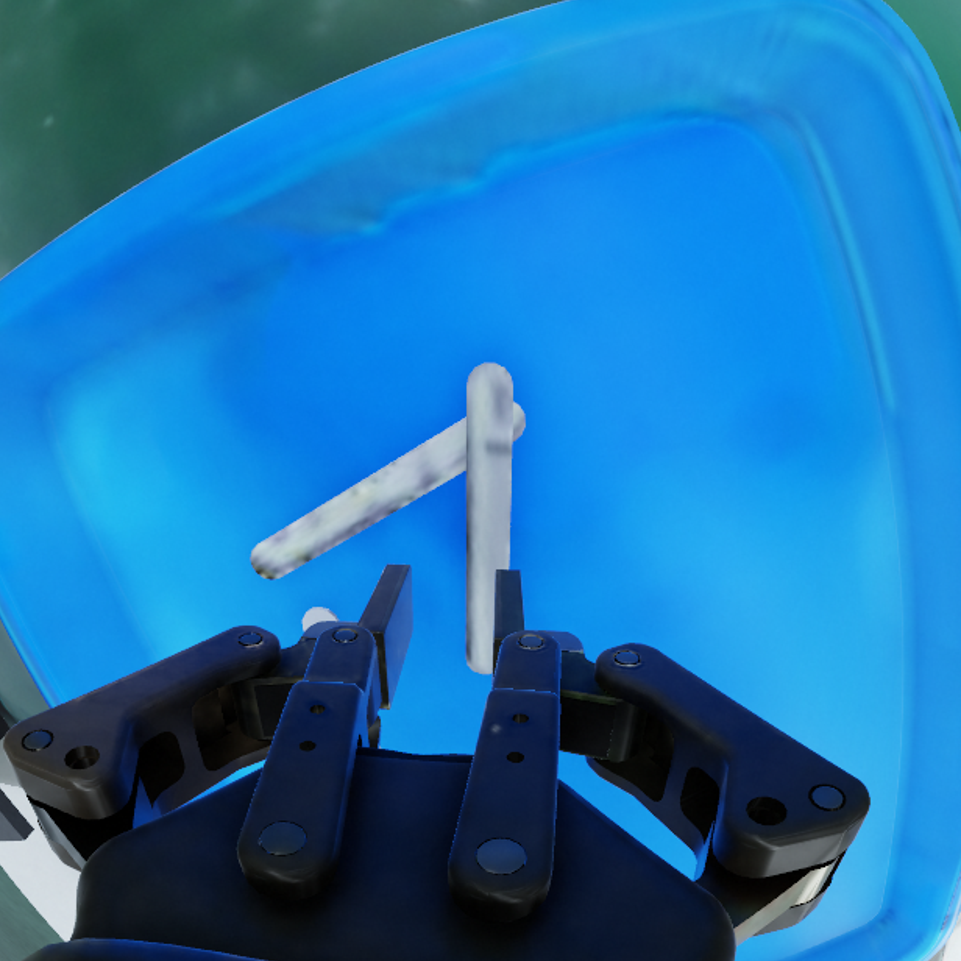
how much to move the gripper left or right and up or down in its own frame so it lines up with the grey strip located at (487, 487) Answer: Right by 0.3 inches / up by 1.1 inches.
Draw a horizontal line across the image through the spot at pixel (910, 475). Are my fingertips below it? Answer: Yes.
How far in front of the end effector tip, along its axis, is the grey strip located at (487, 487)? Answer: 0.8 inches.
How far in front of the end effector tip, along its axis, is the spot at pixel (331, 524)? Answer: 0.9 inches.
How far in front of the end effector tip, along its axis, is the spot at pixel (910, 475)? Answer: 0.7 inches.
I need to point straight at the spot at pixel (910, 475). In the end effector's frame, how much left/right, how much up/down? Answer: Right by 5.9 inches / up by 1.2 inches.
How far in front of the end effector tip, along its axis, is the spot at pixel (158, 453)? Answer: 1.0 inches.
